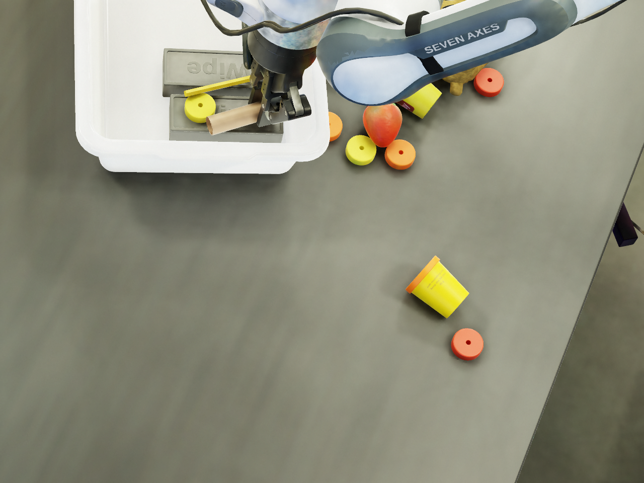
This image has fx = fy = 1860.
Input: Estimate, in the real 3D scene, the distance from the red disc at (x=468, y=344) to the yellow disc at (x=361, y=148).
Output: 0.26 metres
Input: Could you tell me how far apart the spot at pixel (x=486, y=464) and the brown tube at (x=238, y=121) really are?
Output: 0.46 metres
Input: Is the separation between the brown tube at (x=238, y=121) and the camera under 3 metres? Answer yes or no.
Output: yes
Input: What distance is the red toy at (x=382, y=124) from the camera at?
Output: 2.07 metres
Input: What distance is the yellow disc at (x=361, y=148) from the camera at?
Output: 2.09 metres
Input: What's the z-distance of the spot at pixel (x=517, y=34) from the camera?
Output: 1.67 metres
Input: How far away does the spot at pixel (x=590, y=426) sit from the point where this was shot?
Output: 2.79 metres
